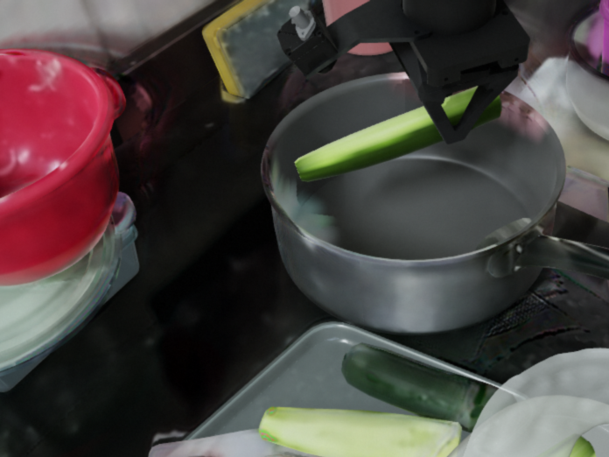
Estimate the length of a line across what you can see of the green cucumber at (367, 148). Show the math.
True span ≈ 2.6 cm
Edge pixels: (361, 130), (374, 165)
Span in the image = √((374 - 361)² + (165 - 130)²) = 37 px
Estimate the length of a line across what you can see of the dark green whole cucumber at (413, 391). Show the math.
True span ≈ 3.3 cm
Edge pixels: (407, 411), (424, 362)
Span in the image = √((424 - 407)² + (411 - 362)²) = 52 px
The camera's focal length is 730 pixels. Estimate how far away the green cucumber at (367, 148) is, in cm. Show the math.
Depth = focal length · true span / span in the image = 730 · 2.6 / 37 = 51.3 cm
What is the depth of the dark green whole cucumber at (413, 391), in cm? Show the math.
Depth = focal length · true span / span in the image = 730 · 3.3 / 52 = 46.3 cm
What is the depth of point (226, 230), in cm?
60.9
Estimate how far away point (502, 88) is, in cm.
47.5
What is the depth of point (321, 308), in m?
0.544
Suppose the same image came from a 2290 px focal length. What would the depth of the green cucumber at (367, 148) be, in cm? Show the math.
Depth = focal length · true span / span in the image = 2290 · 2.6 / 37 = 160.9 cm
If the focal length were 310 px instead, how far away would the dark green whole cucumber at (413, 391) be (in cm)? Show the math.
Depth = focal length · true span / span in the image = 310 · 3.3 / 52 = 19.7 cm
